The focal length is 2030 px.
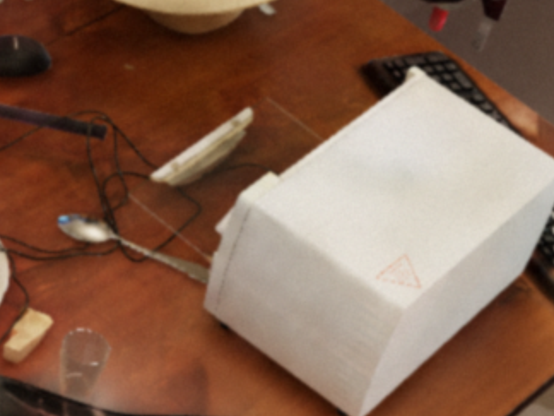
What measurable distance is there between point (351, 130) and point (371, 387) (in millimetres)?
300

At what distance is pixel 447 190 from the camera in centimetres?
226.5

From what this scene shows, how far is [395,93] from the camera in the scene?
2364 millimetres

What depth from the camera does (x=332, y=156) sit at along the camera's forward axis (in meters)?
2.26

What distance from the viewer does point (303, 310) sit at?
219.2 centimetres

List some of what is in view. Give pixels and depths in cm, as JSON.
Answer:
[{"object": "white toaster oven", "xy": [286, 273], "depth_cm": 218.4}, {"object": "spoon", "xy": [93, 233], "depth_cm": 235.7}]

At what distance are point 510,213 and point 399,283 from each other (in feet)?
0.63

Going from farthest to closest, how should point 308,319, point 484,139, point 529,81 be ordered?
point 529,81, point 484,139, point 308,319

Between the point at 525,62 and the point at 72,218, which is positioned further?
the point at 525,62

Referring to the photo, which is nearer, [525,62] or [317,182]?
[317,182]

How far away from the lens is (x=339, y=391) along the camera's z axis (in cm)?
222.1

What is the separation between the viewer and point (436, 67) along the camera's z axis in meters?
2.72

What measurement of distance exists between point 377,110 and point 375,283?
0.28m

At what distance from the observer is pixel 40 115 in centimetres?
242.3

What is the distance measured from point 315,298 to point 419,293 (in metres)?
0.12

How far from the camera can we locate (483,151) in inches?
91.70

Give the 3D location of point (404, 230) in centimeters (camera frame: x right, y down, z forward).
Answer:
(13.8, 2.4, 220.3)

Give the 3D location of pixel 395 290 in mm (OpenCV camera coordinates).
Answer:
(125, 86, 2133)
